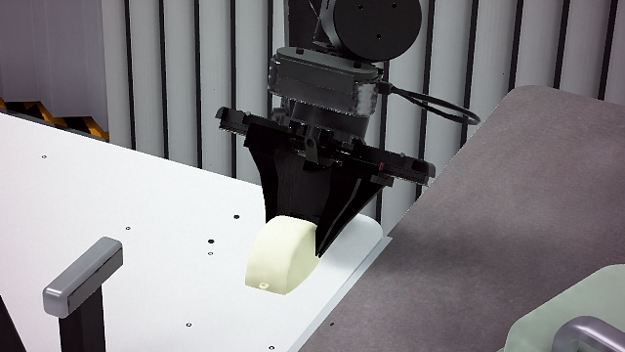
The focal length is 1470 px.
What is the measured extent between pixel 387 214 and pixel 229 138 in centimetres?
33.7

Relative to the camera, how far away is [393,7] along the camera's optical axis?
3.321ft

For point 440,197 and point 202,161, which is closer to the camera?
point 440,197

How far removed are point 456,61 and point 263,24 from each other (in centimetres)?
36.7

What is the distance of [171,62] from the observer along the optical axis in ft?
8.871

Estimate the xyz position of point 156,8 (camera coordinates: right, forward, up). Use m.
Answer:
(-0.284, 2.676, 0.305)

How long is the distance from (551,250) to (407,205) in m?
1.203

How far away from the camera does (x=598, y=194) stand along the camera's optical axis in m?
1.502

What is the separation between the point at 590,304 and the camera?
118.2 cm

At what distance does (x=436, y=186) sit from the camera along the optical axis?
1.508 meters

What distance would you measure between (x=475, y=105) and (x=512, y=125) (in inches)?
32.76

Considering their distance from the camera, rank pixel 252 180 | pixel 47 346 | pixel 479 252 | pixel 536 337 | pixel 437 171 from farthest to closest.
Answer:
1. pixel 252 180
2. pixel 437 171
3. pixel 479 252
4. pixel 47 346
5. pixel 536 337

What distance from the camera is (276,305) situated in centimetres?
132.8

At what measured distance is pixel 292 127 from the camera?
110.2cm

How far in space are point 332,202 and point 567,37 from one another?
52.20 inches

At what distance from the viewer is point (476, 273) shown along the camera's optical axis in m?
1.377

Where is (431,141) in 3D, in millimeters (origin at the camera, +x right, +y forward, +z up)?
(204, 2522, 60)

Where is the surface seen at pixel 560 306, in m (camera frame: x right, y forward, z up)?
(0.199, 1.179, -0.105)

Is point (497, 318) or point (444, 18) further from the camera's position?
point (444, 18)

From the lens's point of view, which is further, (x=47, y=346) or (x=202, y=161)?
(x=202, y=161)

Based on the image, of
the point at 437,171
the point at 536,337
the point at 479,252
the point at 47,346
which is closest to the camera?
the point at 536,337

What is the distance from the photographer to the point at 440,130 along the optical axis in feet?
8.196

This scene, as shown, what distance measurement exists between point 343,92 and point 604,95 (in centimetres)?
140.9
